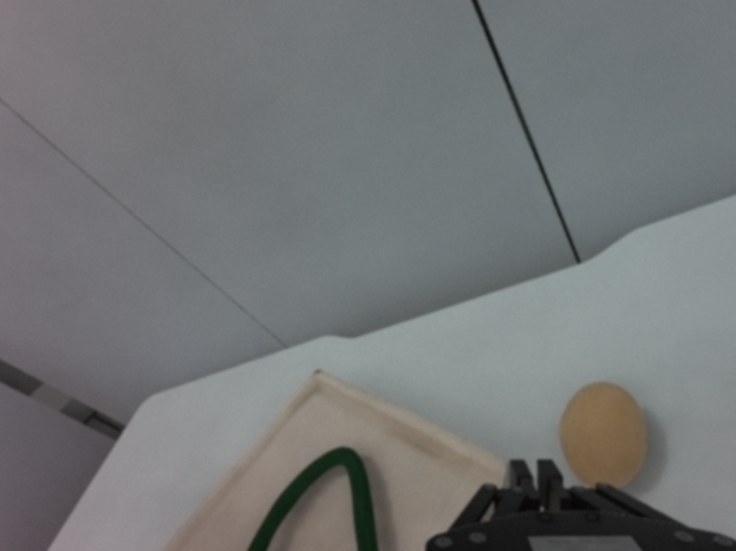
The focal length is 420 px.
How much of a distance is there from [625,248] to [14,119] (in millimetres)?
588

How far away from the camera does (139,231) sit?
1.701ft

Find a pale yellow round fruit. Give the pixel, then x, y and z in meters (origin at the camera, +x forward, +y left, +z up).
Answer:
(591, 428), at (0.229, -0.133, -0.091)

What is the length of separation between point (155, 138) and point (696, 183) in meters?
0.51

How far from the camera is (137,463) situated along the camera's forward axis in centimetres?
62.7

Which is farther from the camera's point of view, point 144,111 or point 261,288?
point 261,288

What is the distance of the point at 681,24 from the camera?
27.8 cm

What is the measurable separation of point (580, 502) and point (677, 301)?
25.0 cm

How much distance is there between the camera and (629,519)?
0.394 feet

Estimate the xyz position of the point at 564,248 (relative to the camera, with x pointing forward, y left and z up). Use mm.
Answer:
(419, -211, 29)

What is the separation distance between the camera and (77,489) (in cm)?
76.1

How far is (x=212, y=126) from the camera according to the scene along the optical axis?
410 millimetres

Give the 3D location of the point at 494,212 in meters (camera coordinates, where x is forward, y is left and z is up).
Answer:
(0.408, -0.131, 0.063)

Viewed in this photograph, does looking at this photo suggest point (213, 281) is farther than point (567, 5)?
Yes

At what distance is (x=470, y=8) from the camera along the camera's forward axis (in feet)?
0.99

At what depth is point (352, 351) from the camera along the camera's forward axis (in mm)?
518

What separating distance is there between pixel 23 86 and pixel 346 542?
1.532 ft

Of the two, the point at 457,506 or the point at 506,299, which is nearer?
the point at 457,506
